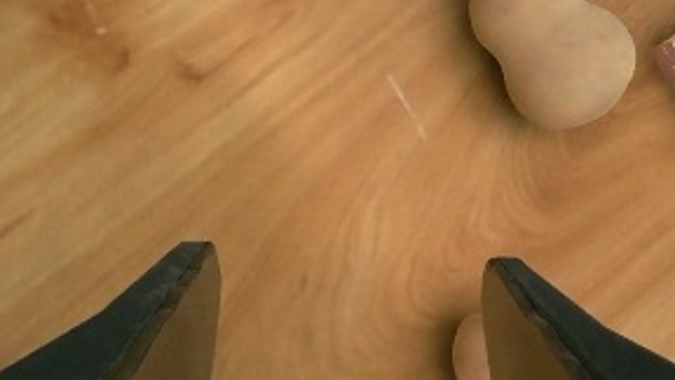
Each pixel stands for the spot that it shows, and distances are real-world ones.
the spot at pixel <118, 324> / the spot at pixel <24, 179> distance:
153 millimetres
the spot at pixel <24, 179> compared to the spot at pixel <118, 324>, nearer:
the spot at pixel <118, 324>
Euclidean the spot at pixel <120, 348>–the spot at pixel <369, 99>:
187 millimetres
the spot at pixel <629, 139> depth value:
303 millimetres
